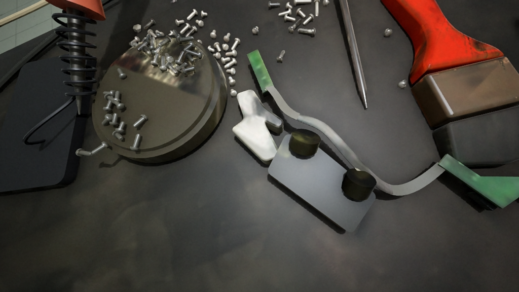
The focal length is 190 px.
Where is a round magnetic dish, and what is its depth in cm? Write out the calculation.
Pixel: (140, 108)
Opposite edges: (139, 161), (180, 35)
Span in the image = sqrt((180 - 139)**2 + (161 - 35)**2) = 133 px
Physical span ~ 9.9 cm
Depth = focal length * physical span / span in the image = 190 * 9.9 / 133 = 14.1 cm
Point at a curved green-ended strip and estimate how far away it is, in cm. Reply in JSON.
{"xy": [485, 187], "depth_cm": 9.8}
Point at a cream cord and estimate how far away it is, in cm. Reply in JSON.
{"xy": [27, 10], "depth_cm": 22.6}
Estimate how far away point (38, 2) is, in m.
0.224
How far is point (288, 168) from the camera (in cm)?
11.3
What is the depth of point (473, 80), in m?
0.111
